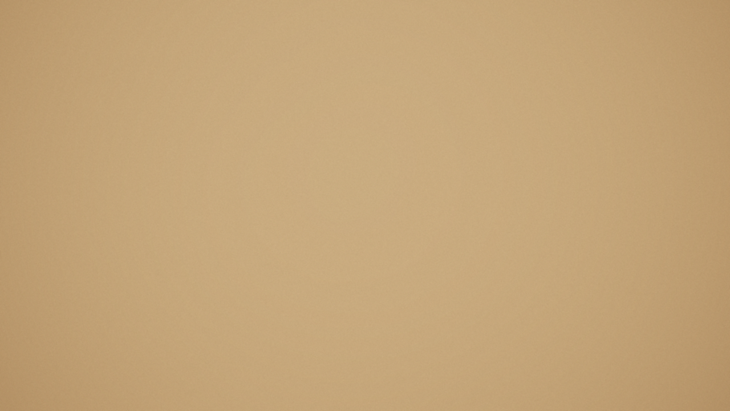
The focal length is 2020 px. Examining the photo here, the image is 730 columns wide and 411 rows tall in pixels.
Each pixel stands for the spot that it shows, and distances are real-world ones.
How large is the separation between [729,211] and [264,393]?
0.122 metres

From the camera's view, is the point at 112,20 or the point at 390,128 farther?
the point at 390,128

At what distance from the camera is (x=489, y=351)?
50.2cm

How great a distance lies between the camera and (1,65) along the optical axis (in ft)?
1.326

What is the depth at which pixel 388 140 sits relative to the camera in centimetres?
44.8

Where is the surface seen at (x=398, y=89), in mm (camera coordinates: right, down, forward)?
(7, -25, 440)

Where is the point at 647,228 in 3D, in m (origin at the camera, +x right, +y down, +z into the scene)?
(0.069, 0.006, 0.492)

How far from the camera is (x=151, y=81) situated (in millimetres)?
418

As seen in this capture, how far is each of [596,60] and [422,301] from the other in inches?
2.92

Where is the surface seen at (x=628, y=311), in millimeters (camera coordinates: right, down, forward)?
(66, 27, 509)

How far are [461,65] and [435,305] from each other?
0.230 ft

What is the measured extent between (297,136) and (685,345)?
0.139 metres

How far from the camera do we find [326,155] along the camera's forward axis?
1.461 feet

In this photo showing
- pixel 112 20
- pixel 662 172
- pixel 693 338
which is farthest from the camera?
pixel 693 338

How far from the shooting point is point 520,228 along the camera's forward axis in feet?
1.569

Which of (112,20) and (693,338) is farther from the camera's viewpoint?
(693,338)

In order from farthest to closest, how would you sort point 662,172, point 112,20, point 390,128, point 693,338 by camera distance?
point 693,338 → point 662,172 → point 390,128 → point 112,20

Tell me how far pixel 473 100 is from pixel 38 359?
11.4 centimetres

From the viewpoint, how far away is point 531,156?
0.465 metres

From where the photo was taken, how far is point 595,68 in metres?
0.454

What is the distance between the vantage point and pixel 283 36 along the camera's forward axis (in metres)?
0.421
